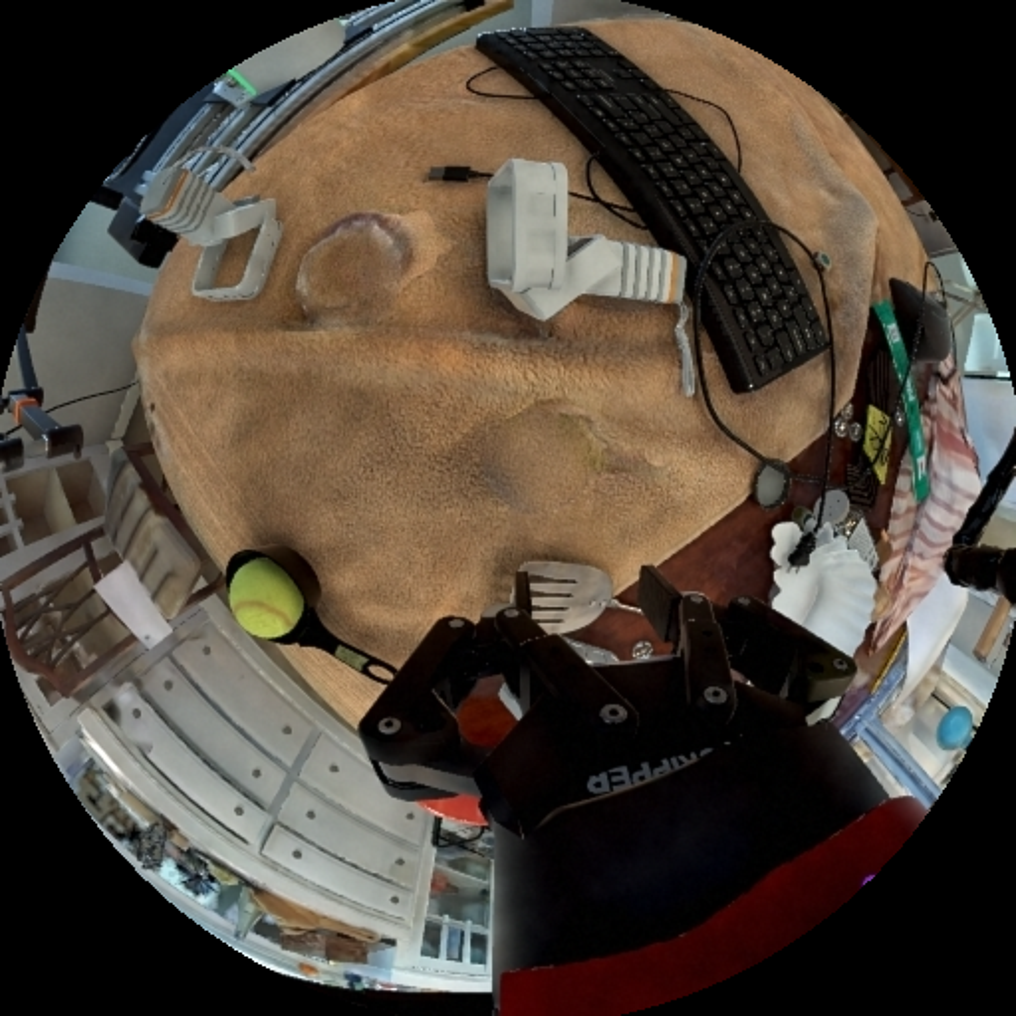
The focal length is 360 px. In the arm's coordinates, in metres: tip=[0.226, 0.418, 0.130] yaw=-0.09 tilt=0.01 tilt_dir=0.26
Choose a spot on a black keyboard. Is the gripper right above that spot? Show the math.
Black keyboard: at (661, 169)
Where the gripper would land: (559, 528)
Gap right in the picture ~ 0.087 m
Gap up in the picture ~ 0.282 m
Picture right, in the arm's axes = (cos(yaw), sin(yaw)) = (cos(-0.09), sin(-0.09)) = (0.996, -0.090)
Picture up, in the arm's axes = (-sin(yaw), cos(yaw)) = (0.090, 0.996)
Move = gap right * picture right + gap up * picture up = 0.087 * (0.996, -0.090) + 0.282 * (0.090, 0.996) = (0.112, 0.273) m
New position = tip + move = (0.226, 0.418) + (0.112, 0.273) = (0.338, 0.691) m
Length of the move = sqrt(0.112**2 + 0.273**2) = 0.295 m
Lined up (within 0.02 m)? 0.295 >= 0.02, so no
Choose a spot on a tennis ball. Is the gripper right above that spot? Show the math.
Tennis ball: at (280, 608)
Where the gripper would land: (559, 528)
Gap right in the picture ~ -0.203 m
Gap up in the picture ~ -0.042 m
Picture right, in the arm's axes = (cos(yaw), sin(yaw)) = (cos(-0.09), sin(-0.09)) = (0.996, -0.090)
Picture up, in the arm's axes = (-sin(yaw), cos(yaw)) = (0.090, 0.996)
Move = gap right * picture right + gap up * picture up = -0.203 * (0.996, -0.090) + (-0.042) * (0.090, 0.996) = (-0.206, -0.024) m
New position = tip + move = (0.226, 0.418) + (-0.206, -0.024) = (0.020, 0.394) m
Length of the move = sqrt((-0.206)**2 + (-0.024)**2) = 0.207 m
Lined up (within 0.02 m)? 0.207 >= 0.02, so no
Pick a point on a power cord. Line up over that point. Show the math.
Power cord: at (796, 562)
Where the gripper would land: (559, 528)
Gap right in the picture ~ 0.226 m
Gap up in the picture ~ -0.040 m
Picture right, in the arm's axes = (cos(yaw), sin(yaw)) = (cos(-0.09), sin(-0.09)) = (0.996, -0.090)
Picture up, in the arm's axes = (-sin(yaw), cos(yaw)) = (0.090, 0.996)
Move = gap right * picture right + gap up * picture up = 0.226 * (0.996, -0.090) + (-0.040) * (0.090, 0.996) = (0.221, -0.060) m
New position = tip + move = (0.226, 0.418) + (0.221, -0.060) = (0.447, 0.358) m
Length of the move = sqrt(0.221**2 + (-0.060)**2) = 0.229 m
Already lined up (within 0.02 m)? 0.229 >= 0.02, so no
